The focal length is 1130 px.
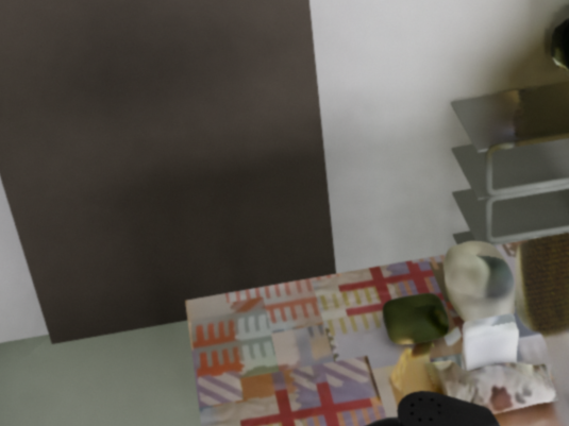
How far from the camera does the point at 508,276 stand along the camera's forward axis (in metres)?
2.397

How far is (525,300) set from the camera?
99.16 inches

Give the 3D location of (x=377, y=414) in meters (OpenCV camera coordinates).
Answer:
(0.187, 0.408, 2.281)

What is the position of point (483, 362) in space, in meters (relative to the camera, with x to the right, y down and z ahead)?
(0.398, 0.301, 2.276)

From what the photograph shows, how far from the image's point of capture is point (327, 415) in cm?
229.3

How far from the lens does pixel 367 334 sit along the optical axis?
2.481 meters

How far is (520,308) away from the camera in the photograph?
249.8cm

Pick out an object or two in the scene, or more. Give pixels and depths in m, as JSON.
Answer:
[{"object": "white patterned plastic packet", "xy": [519, 389], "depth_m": 2.232}, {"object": "dark green packet", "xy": [429, 323], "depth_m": 2.405}, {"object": "white box", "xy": [483, 333], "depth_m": 2.248}]

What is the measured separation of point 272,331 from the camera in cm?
251.8

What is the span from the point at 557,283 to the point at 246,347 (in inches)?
28.04

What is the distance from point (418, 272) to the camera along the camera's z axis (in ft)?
8.646

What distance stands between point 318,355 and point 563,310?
541 mm

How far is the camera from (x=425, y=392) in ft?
5.104
